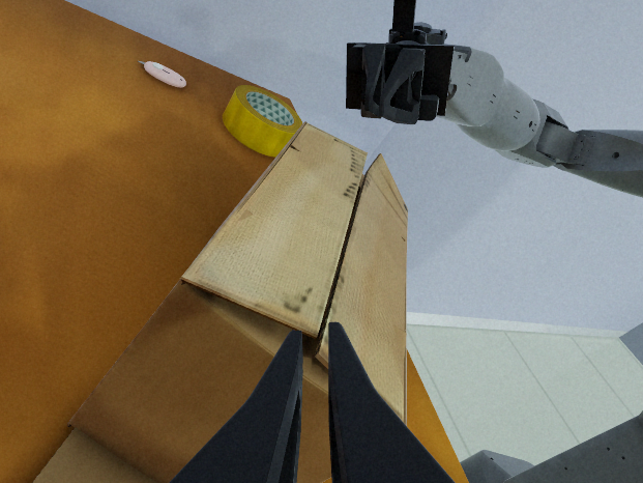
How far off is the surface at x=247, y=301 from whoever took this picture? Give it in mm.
From where the picture was taken, the surface at x=247, y=301 is about 155 mm away.
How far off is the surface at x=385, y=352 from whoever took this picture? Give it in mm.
From where the picture was taken, the surface at x=385, y=352 is about 196 mm away.
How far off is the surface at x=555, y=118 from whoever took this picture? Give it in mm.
From where the picture was taken, the surface at x=555, y=118 is about 741 mm away.
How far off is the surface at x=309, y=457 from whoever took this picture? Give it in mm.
From where the picture was taken, the surface at x=309, y=457 is about 192 mm away.
